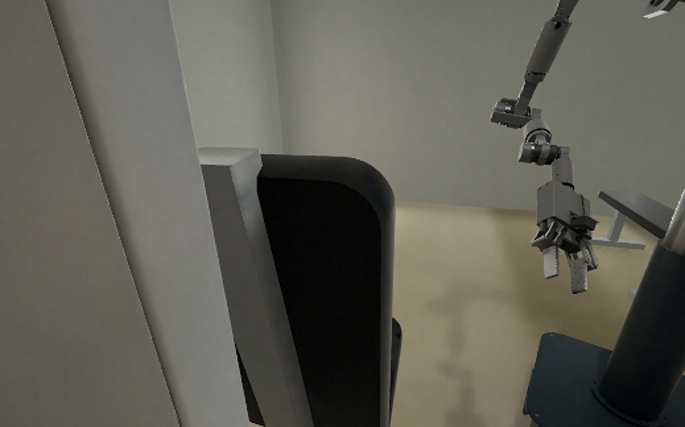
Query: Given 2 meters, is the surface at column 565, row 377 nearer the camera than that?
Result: Yes.
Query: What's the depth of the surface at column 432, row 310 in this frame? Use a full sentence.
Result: The camera sees the surface at column 432, row 310 at a depth of 1.885 meters.
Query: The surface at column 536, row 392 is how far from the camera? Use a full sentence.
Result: In this image, the depth of the surface at column 536, row 392 is roughly 1.051 meters.
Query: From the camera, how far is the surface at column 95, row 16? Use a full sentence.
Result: The picture puts the surface at column 95, row 16 at a depth of 0.115 meters.
